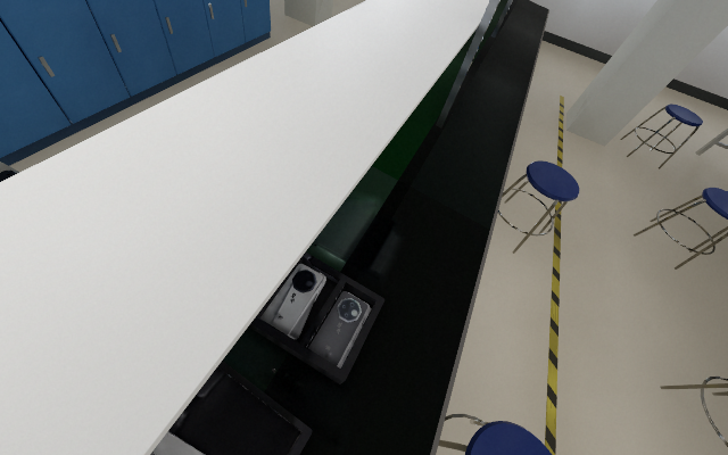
Operator: What's the as-the-crow-flies distance from the surface at (296,311) to the surface at (381,281)? No need to be exact. Tell me briefly.
Robot: My estimate is 10 in.
Operator: dist the black tray at (342,282) to the surface at (291,369)? No need to be exact. Tell me briefly.
Robot: Best guess: 9 in.
Operator: I'd like the distance from the camera to the black tray at (342,282). No need to be exact. Tell me briefly.
Robot: Close to 30 in.
